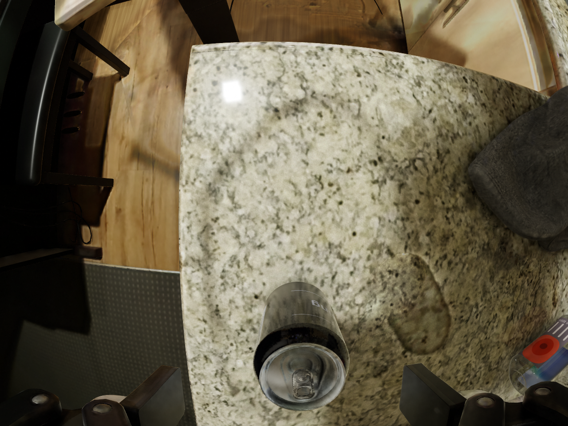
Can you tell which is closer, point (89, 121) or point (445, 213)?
point (445, 213)

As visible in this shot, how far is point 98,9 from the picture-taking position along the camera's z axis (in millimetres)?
243

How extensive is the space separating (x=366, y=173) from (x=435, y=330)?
0.198m

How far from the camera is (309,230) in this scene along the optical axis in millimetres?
275

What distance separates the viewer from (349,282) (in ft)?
0.910

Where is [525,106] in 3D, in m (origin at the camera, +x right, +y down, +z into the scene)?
(0.318, -0.140, 0.265)

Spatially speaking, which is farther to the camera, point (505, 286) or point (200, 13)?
point (200, 13)

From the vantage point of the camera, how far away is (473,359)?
0.281 meters

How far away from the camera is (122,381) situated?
3.874 feet

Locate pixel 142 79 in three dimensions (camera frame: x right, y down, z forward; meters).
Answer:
(-0.649, -0.614, 1.108)

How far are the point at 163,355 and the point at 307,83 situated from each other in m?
1.348

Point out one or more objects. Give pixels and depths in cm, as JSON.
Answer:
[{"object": "drink can", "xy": [307, 339], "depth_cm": 16.1}, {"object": "stool", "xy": [17, 136], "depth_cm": 62.3}]

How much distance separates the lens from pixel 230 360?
11.14 inches

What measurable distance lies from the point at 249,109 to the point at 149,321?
1.226m

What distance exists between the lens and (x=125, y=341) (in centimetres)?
116.8

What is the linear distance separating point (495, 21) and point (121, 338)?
1839 mm

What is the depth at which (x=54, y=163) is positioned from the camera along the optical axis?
1070 millimetres

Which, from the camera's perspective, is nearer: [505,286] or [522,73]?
[505,286]
